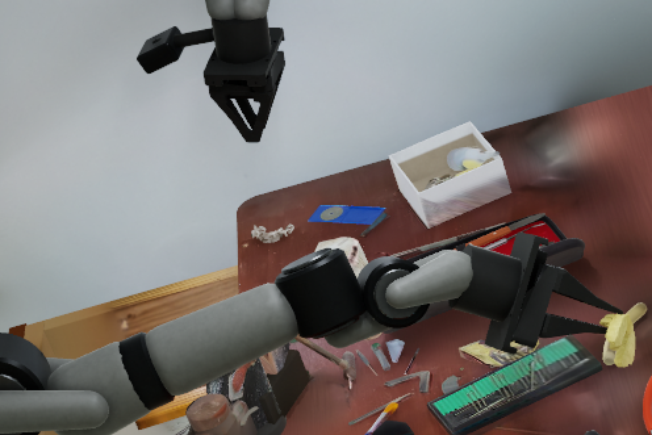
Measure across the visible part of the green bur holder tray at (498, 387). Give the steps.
True size ≈ 15.5 cm
Opposite edges: (439, 422), (588, 350)
Apparent size = √((588 - 439)² + (422 - 350)²) = 165 px
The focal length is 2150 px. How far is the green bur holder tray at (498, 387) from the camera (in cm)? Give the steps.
Depth = focal length · true size / apparent size = 2150 · 15.5 / 165 = 202.0 cm
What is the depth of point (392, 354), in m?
2.072
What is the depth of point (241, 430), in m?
1.969
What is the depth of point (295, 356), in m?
2.038
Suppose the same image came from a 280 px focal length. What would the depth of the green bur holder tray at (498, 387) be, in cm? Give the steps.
Depth = focal length · true size / apparent size = 280 · 15.5 / 165 = 26.3 cm
